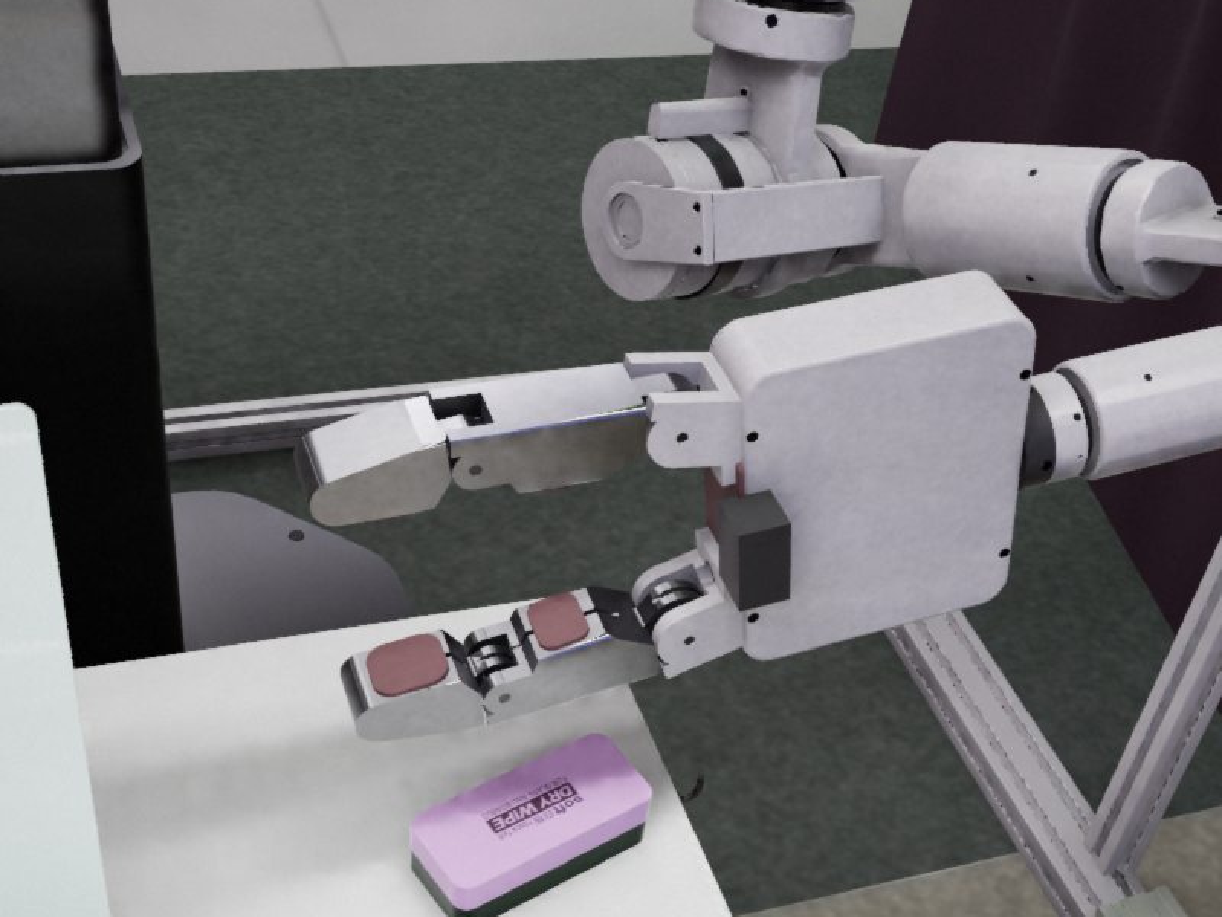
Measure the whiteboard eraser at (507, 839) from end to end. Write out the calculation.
Real span ≈ 11.2 cm
Edges: (421, 883), (639, 774)
Span in the image = sqrt((639 - 421)^2 + (883 - 774)^2) = 244 px
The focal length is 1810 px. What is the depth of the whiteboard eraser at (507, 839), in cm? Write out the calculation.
Depth = focal length * real span / span in the image = 1810 * 11.2 / 244 = 83.1 cm
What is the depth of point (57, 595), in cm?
63.0
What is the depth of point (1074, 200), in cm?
86.1
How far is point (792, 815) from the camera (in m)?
1.711
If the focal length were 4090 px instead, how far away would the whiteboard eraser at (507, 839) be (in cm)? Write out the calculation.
Depth = focal length * real span / span in the image = 4090 * 11.2 / 244 = 187.7 cm
